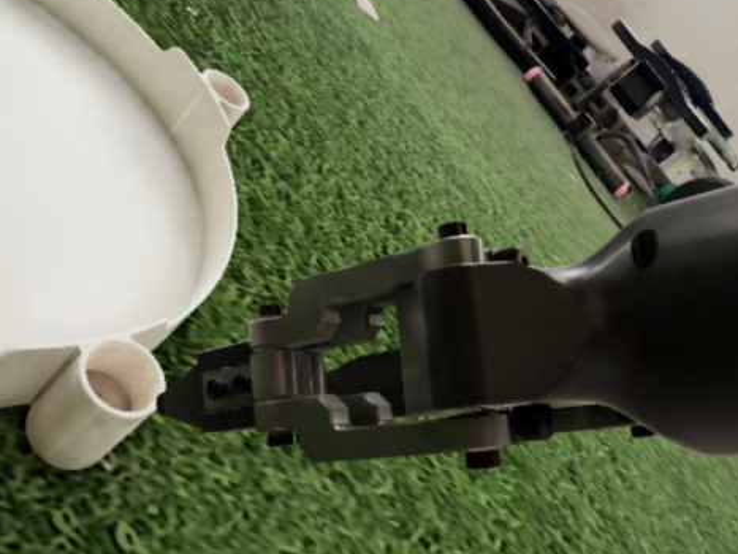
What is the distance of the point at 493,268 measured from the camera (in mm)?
121

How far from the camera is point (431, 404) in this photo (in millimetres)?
121

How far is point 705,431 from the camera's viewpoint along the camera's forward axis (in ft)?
0.394

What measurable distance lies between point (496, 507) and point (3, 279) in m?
0.334

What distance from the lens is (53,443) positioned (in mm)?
271

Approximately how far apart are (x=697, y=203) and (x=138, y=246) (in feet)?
1.036

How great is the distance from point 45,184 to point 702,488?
0.739 meters

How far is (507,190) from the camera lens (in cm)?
93.8

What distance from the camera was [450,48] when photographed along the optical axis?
48.86 inches

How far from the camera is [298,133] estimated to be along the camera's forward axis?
0.607m

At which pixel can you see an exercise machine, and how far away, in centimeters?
[658, 86], 147.5 centimeters

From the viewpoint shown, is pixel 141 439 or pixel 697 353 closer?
pixel 697 353

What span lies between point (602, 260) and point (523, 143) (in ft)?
3.640

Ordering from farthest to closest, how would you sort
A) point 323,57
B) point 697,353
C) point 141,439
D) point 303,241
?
point 323,57
point 303,241
point 141,439
point 697,353

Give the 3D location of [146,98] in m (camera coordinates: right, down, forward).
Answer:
(-0.147, -0.118, 0.471)

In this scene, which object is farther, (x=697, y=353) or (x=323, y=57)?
(x=323, y=57)

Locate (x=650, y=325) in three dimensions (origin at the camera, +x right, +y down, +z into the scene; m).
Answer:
(0.047, 0.008, 0.119)

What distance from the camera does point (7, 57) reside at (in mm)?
403
